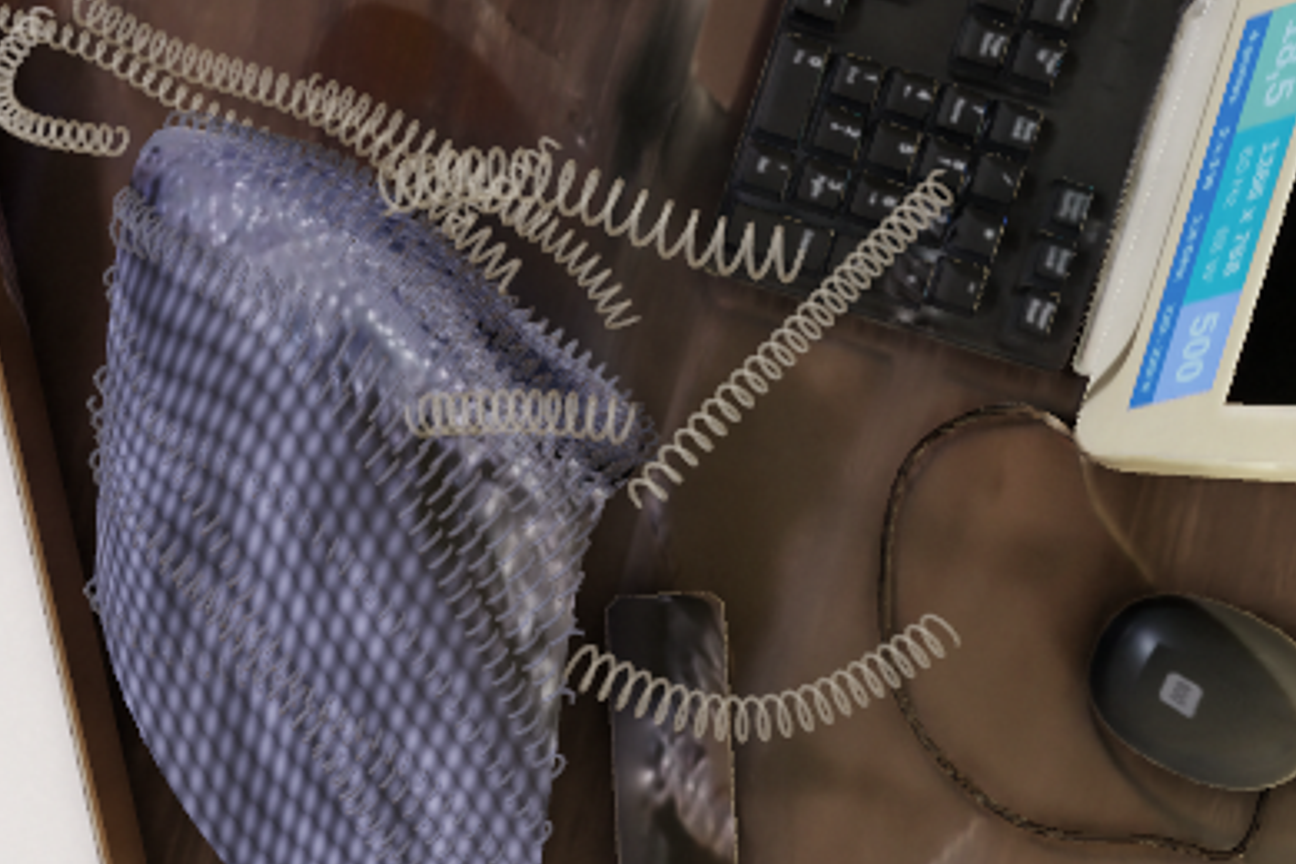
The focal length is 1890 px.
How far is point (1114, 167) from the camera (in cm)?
63.4
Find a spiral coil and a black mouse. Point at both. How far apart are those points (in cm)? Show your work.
Spiral coil: pixel (1, 117), depth: about 59.4 cm
Black mouse: pixel (1148, 682), depth: about 62.5 cm
Difference across the image: about 41.4 cm
Depth difference = 62.5 - 59.4 = 3.1 cm
Straight-line distance = sqrt(difference across the image^2 + depth difference^2) = sqrt(41.4^2 + 3.1^2) = 41.5 cm
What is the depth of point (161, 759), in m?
0.62
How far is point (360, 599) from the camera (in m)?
0.57
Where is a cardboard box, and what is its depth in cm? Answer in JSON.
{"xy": [84, 706], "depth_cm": 63.1}
